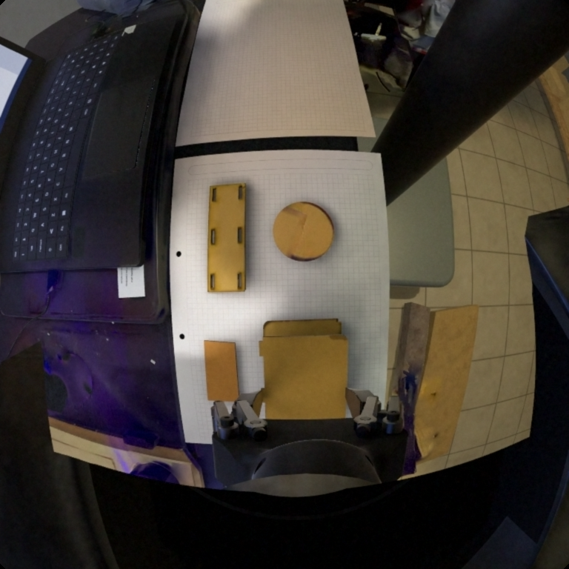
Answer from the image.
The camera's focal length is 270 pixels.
Prompt: Which has the larger distance to the camera, the paper sheet seen at (253, 75) or the spot at pixel (233, 447)?
(1) the paper sheet seen at (253, 75)
(2) the spot at pixel (233, 447)
Response: 1

Prompt: Which has the larger distance to the camera, the spot at pixel (311, 496) or the round wooden disc seen at (306, 233)?
(1) the round wooden disc seen at (306, 233)
(2) the spot at pixel (311, 496)
Response: 1

Prompt: Which has the larger distance to the camera, the spot at pixel (298, 411) or the spot at pixel (245, 355)?
(1) the spot at pixel (245, 355)
(2) the spot at pixel (298, 411)
Response: 1

Prompt: Which has the larger distance to the camera, the spot at pixel (318, 212) or the spot at pixel (347, 567)?
(1) the spot at pixel (347, 567)
(2) the spot at pixel (318, 212)
Response: 2

Prompt: What depth would a depth sensor at the camera report for the spot at pixel (71, 441)?
(1) 250 mm
(2) 519 mm
(3) 121 mm
Response: 1

Prompt: Distance of the paper sheet seen at (253, 75) relative to the round wooden disc seen at (306, 233)?
(1) 21 mm
(2) 95 mm
(3) 204 mm
(4) 44 mm
Response: 3

Prompt: Tell me the distance between the spot at pixel (245, 355) and the spot at pixel (311, 496).
(1) 125 mm
(2) 248 mm
(3) 63 mm
Response: 2

